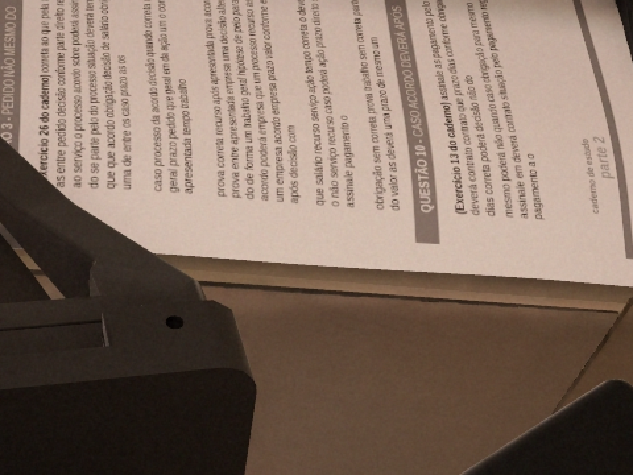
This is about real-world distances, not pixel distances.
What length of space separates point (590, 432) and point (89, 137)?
0.14m

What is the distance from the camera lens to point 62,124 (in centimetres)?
36.9

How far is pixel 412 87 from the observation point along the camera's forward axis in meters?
0.40

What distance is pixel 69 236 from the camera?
283 millimetres

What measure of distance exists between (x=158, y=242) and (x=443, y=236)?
2.40 inches

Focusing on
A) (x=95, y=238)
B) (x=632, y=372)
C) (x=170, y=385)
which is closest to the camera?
(x=170, y=385)

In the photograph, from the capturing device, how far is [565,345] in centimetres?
41.7

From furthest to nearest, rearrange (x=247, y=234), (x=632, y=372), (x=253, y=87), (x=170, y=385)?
1. (x=632, y=372)
2. (x=253, y=87)
3. (x=247, y=234)
4. (x=170, y=385)

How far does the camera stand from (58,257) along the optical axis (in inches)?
11.28

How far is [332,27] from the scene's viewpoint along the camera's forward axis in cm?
40.2

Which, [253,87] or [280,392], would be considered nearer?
[253,87]

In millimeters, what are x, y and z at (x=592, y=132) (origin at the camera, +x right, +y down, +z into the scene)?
(63, -24, 396)

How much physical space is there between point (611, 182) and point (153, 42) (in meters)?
0.11

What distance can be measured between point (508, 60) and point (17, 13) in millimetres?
114

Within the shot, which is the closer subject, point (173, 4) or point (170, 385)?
point (170, 385)

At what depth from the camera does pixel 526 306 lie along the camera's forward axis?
0.40 metres

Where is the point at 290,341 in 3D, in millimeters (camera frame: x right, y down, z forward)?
(-6, 25, 412)

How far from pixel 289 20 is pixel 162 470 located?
18.1 centimetres

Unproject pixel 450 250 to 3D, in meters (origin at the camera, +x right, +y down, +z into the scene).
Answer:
(0.028, 0.003, 0.366)

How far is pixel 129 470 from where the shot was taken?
0.786 ft

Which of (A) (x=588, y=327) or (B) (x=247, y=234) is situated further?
(A) (x=588, y=327)

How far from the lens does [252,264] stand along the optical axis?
0.39 metres

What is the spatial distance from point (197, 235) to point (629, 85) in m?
0.12
